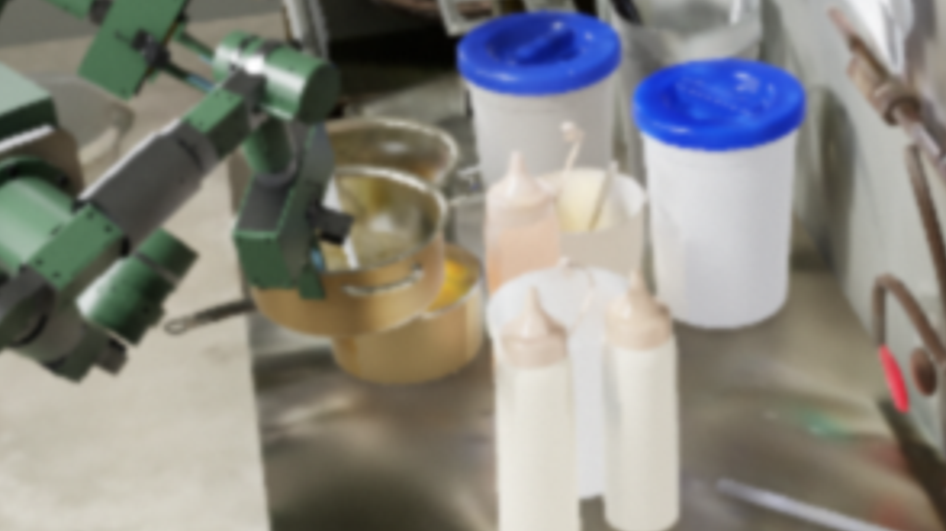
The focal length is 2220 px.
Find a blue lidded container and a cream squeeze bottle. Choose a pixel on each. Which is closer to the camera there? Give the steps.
Blue lidded container: at (715, 210), depth ≈ 230.4 cm
Cream squeeze bottle: at (651, 381), depth ≈ 198.7 cm
Depths: 198.7 < 230.4
Answer: cream squeeze bottle
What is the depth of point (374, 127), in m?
2.587
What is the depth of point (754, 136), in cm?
224.8
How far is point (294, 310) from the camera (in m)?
2.111
